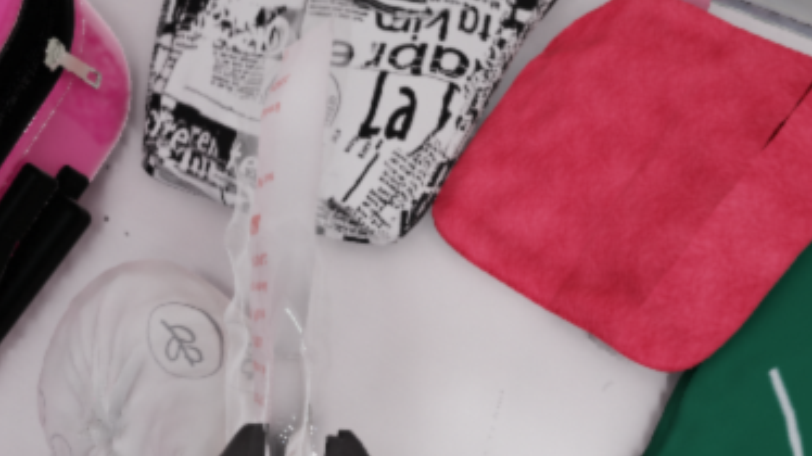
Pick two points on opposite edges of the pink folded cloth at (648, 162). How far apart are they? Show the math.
Physical span ≈ 17.5 cm
Edges: (525, 65), (785, 271)
Span in the image = √((785 - 525)² + (271 - 65)²) = 332 px
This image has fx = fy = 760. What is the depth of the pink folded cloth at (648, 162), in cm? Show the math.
Depth = focal length × physical span / span in the image = 760 × 17.5 / 332 = 40.1 cm
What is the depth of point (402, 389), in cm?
43.4
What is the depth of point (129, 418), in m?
0.348
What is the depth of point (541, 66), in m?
0.427
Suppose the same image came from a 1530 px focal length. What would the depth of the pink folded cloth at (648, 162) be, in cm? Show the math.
Depth = focal length × physical span / span in the image = 1530 × 17.5 / 332 = 80.6 cm
